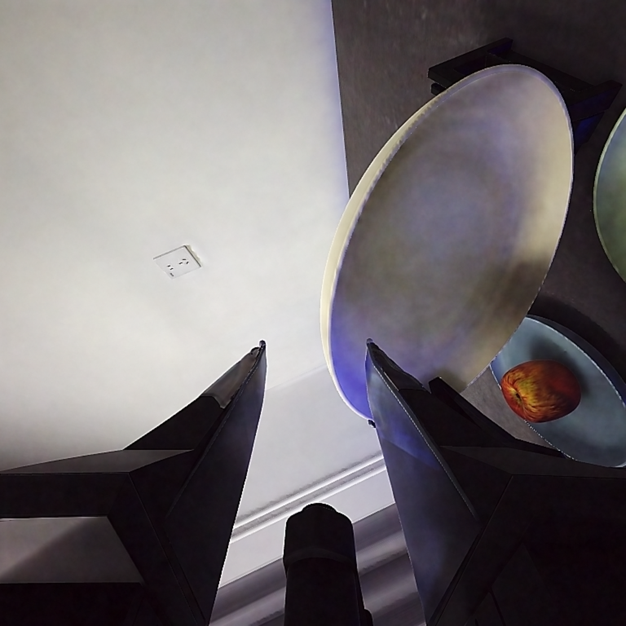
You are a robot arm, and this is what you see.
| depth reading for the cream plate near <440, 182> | 16.7 cm |
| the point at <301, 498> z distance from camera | 145.5 cm |
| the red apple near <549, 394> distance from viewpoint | 34.1 cm |
